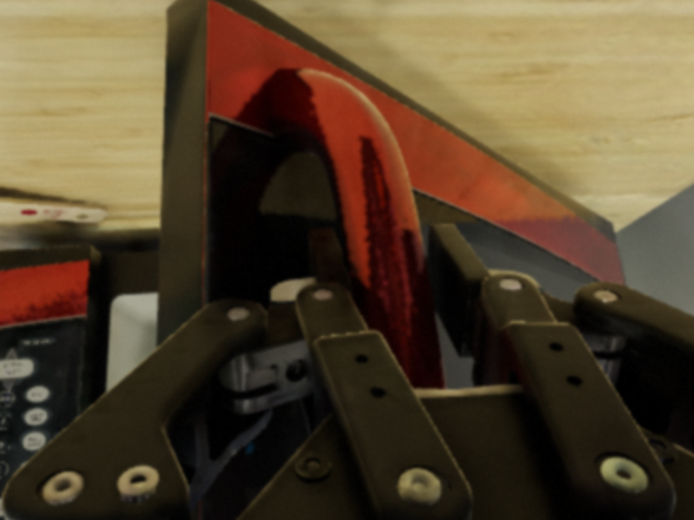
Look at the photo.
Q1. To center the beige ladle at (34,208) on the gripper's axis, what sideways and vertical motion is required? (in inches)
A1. 7.6 inches to the left, 2.5 inches down

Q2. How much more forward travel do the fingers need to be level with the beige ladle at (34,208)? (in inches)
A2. 8.5 inches

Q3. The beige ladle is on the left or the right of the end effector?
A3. left

